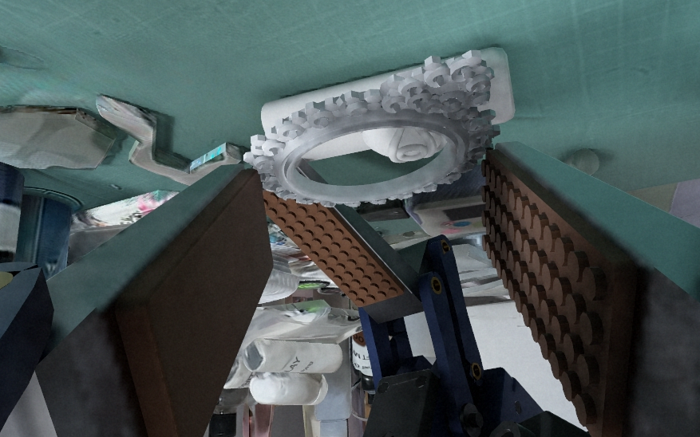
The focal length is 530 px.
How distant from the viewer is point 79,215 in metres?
0.236

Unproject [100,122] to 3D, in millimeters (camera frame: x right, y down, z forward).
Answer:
(-74, -28, 158)

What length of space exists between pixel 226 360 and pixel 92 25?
8.9 cm

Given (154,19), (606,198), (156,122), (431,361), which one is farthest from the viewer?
(431,361)

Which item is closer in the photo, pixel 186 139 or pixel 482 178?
pixel 186 139

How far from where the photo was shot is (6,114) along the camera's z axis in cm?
14.7

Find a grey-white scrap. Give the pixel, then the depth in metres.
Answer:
(231, 154), 0.178 metres

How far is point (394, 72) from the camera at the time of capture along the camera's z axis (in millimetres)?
134

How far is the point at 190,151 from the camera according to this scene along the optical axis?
0.183 metres

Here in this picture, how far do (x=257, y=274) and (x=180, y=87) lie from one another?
0.077 meters

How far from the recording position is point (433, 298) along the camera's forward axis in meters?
0.170

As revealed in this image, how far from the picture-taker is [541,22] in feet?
0.411

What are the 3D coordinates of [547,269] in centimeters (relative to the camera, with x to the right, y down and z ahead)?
(2.3, 0.6, 6.1)

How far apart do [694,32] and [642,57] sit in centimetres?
1.3

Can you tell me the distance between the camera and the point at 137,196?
0.723ft

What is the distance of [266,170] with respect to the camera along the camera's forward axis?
9.7cm

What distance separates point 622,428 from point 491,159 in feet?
0.168

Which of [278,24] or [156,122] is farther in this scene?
[156,122]
